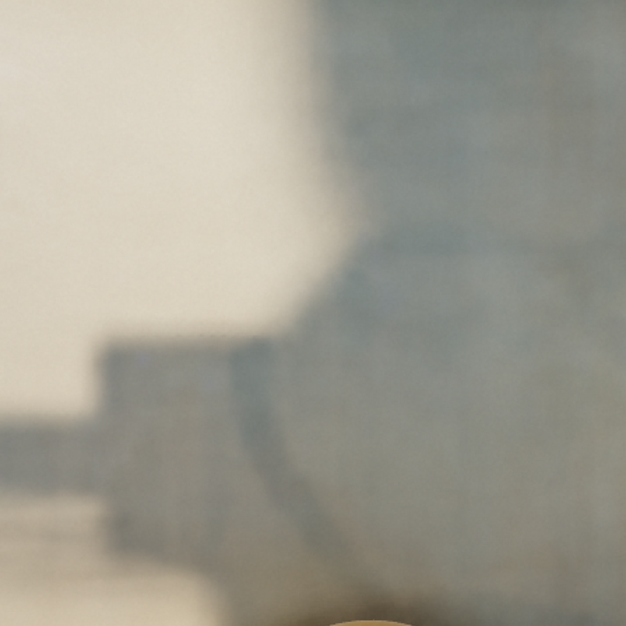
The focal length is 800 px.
Give me the range from the camera to the point at (x=154, y=403). Reply in plain English.
In this image, the depth of the point at (x=154, y=403) is roughly 159 millimetres.
Depth to the point at (x=521, y=139), please. Reply in plain English.
The distance from the camera to the point at (x=521, y=139) is 144 millimetres.
In this picture, how far from the camera is the point at (x=523, y=115)? Reply in plain English.
The estimated depth of the point at (x=523, y=115) from the camera is 143 millimetres.
If I'm looking through this camera, how far away is the point at (x=573, y=309)? Reply in plain English.
The estimated depth of the point at (x=573, y=309) from the camera is 150 millimetres.
